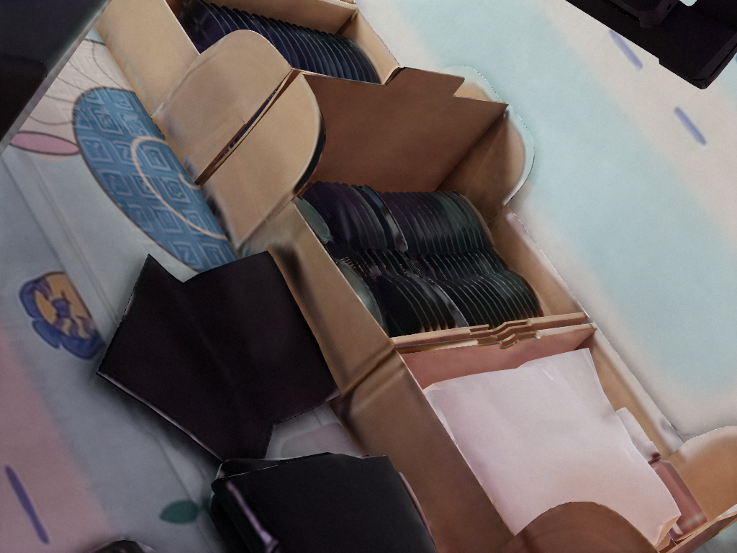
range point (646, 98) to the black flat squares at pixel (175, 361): 41 cm
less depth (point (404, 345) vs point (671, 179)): point (404, 345)
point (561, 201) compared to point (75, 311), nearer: point (75, 311)
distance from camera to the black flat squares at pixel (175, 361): 59 cm
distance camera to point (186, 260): 66 cm
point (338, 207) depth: 76 cm
